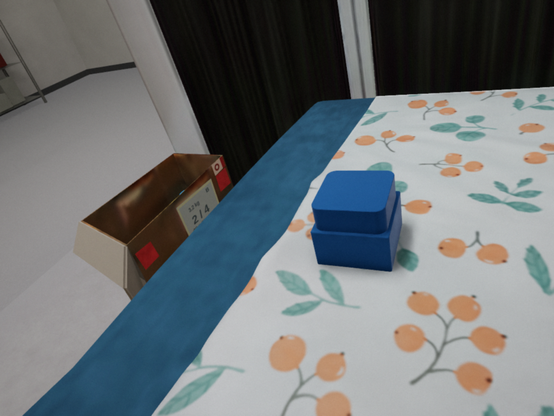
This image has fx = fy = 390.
Query: Depth of point (192,311) from the viewer in centimetres? A rough figure will do. Reply in plain English.
Result: About 33 cm.
Query: Checking: how far is the blue block near (362,218) from my camera right now in centimetres? A rough figure will do. Reply in plain English.
Result: It's 29 cm away.
Query: Taking depth into account, what's the distance between the blue block near (362,218) and point (532,409) in centimetres? A rough figure will do. Reply in plain English.
Result: 15 cm
Query: How much distance separates the camera from point (336,175) in centimetres? A rough figure will do. Reply in plain English.
Result: 34 cm or so.
Query: Camera-to-point (335,341) range in centimetres? A rough figure will do. Reply in plain English.
Result: Somewhere near 27 cm.
